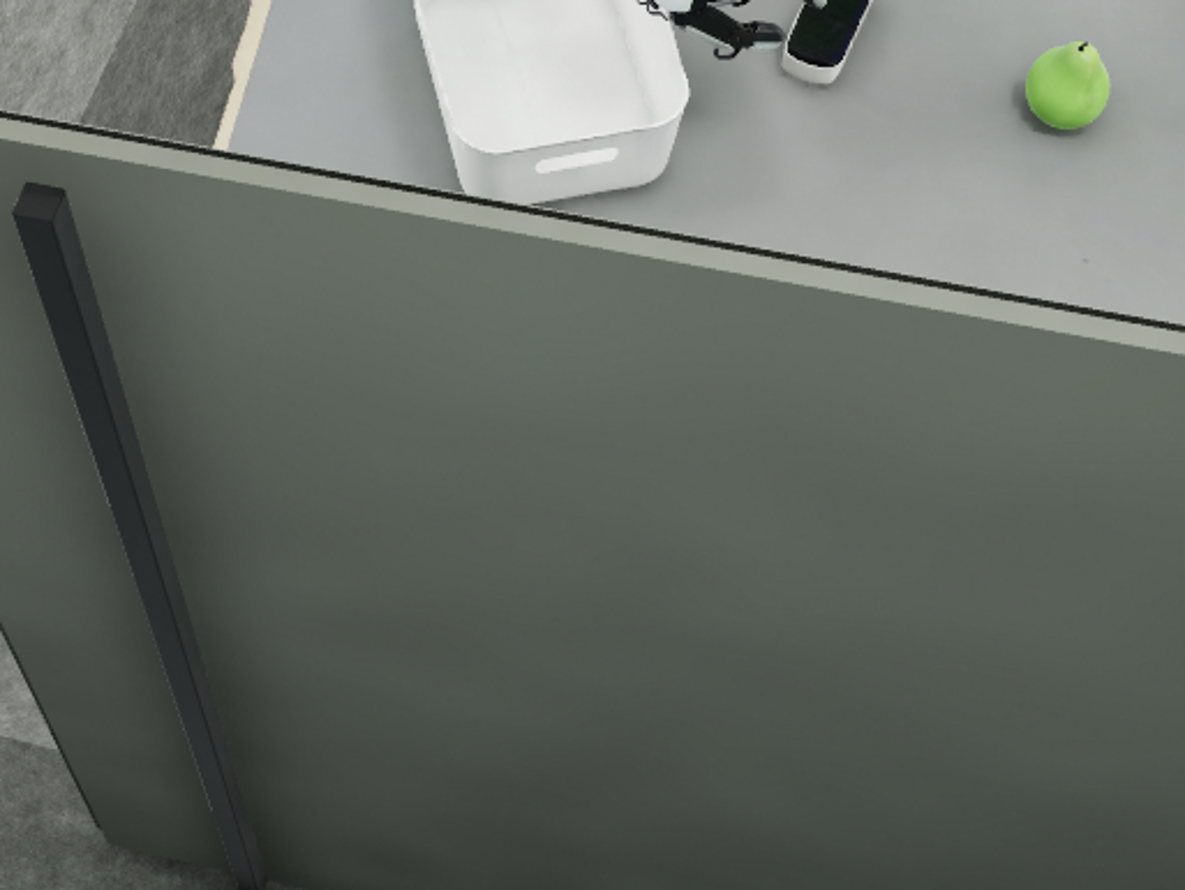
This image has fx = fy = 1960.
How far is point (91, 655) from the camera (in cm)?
171.9
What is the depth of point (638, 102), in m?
1.74
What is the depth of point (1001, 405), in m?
1.08
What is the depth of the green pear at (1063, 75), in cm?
170.0
